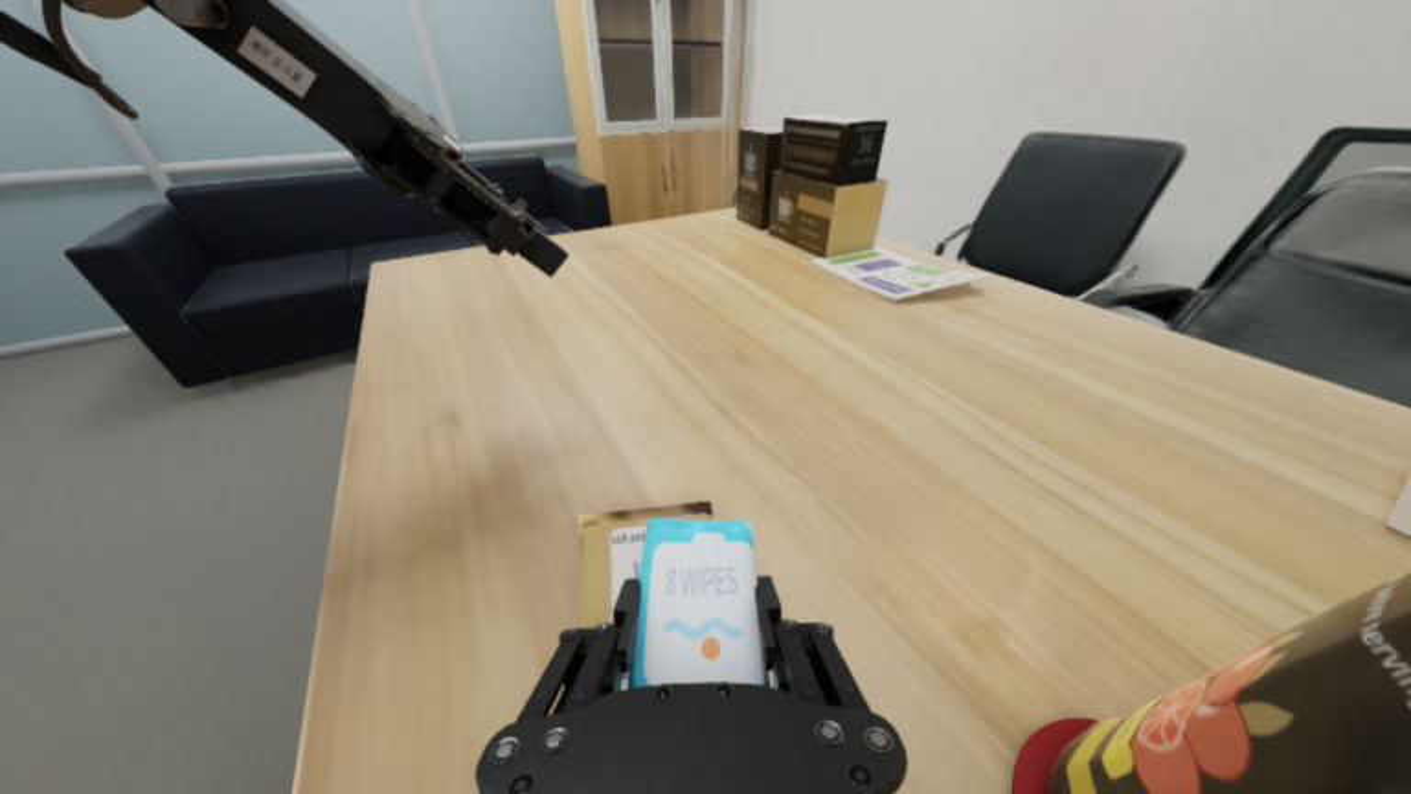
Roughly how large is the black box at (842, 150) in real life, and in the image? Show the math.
Real span ≈ 14.3 cm
Endpoints: (782, 146), (879, 154)
Span in the image = √((879 − 782)² + (154 − 146)²) = 97 px
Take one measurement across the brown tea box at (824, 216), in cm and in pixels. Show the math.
Real span ≈ 17.5 cm
Endpoints: (770, 212), (879, 220)
Span in the image = √((879 − 770)² + (220 − 212)²) = 109 px
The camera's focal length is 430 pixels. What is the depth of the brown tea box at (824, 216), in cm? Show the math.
Depth = focal length × real span ÷ span in the image = 430 × 17.5 ÷ 109 = 69.0 cm
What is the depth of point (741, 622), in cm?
14.5
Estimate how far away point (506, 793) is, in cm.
8.4
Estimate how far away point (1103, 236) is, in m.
1.15
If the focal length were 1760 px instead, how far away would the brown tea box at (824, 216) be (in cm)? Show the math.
Depth = focal length × real span ÷ span in the image = 1760 × 17.5 ÷ 109 = 282.6 cm
